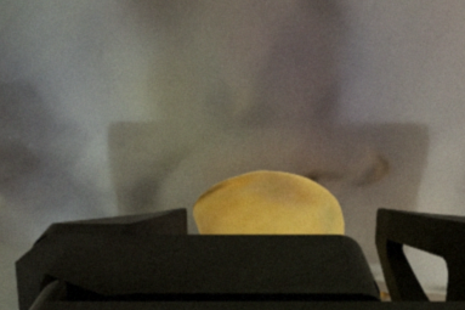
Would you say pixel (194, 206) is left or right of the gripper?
Should be left.

